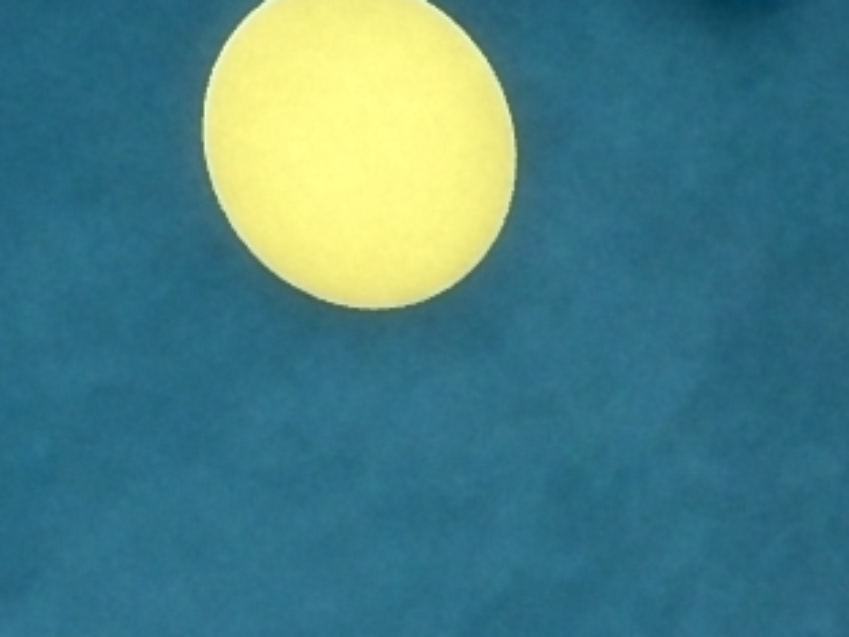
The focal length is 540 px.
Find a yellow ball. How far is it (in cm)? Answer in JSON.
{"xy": [341, 112], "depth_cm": 6.5}
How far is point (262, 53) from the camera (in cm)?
6.7
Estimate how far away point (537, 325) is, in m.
0.118
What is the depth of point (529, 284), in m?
0.118
